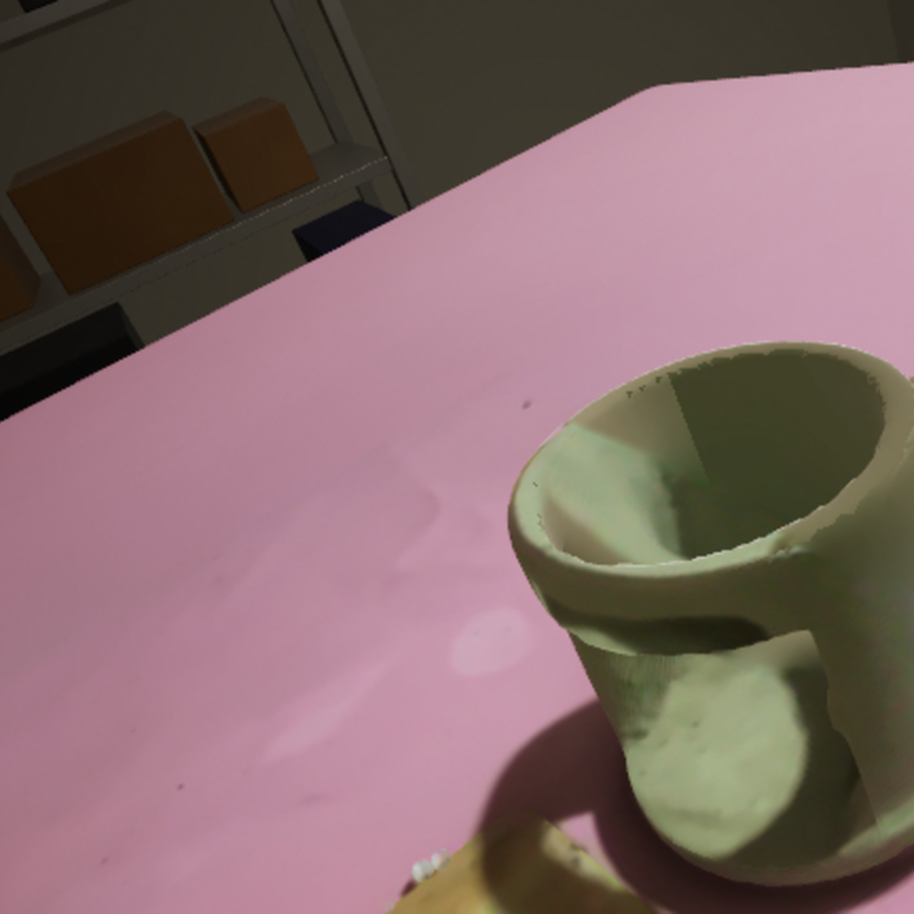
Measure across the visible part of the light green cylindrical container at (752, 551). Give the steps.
True size ~ 10.4 cm
Edge pixels: (663, 366), (903, 850)
Apparent size = sqrt((903 - 663)**2 + (850 - 366)**2) = 540 px
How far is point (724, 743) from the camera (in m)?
0.225
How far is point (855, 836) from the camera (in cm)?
19.4
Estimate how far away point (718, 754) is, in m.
0.223
